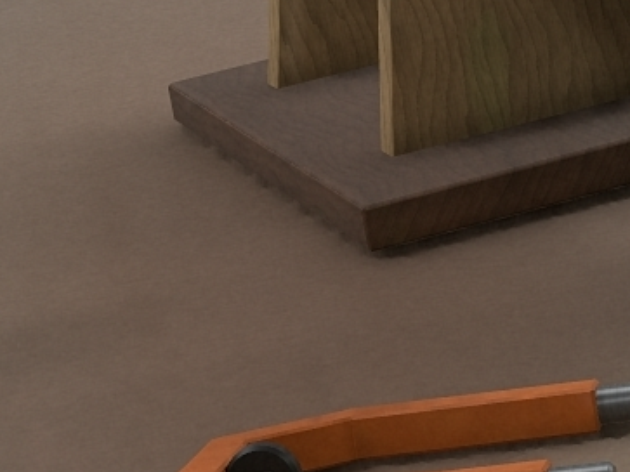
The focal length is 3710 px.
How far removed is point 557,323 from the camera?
0.965 meters

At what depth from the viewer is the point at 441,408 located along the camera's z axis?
87.6 cm

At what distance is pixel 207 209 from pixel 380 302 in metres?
0.146

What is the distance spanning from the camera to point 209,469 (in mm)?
846

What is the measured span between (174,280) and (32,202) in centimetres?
13.5

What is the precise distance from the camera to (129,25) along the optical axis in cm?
144.7

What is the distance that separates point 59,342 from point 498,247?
0.415ft

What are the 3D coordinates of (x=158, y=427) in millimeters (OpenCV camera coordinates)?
(-40, 49, 942)

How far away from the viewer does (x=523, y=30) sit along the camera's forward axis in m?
1.105

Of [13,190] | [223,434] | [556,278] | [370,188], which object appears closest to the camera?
[223,434]

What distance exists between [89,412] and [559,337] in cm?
12.4

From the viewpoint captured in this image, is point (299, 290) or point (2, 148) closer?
point (299, 290)

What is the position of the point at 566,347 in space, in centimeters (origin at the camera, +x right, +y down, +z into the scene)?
(6.4, 2.9, 94.4)

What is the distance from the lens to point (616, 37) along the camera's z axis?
1114 mm

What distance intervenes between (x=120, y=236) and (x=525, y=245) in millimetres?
150

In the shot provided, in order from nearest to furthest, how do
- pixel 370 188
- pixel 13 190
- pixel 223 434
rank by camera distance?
1. pixel 223 434
2. pixel 370 188
3. pixel 13 190

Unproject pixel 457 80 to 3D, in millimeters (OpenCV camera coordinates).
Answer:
(42, -46, 1102)

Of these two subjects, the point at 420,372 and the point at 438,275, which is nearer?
the point at 420,372

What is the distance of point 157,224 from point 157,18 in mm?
321

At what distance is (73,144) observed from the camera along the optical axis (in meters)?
1.266

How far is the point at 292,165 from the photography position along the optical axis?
44.00 inches

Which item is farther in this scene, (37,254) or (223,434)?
(37,254)

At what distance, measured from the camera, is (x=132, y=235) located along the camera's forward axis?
1.134m
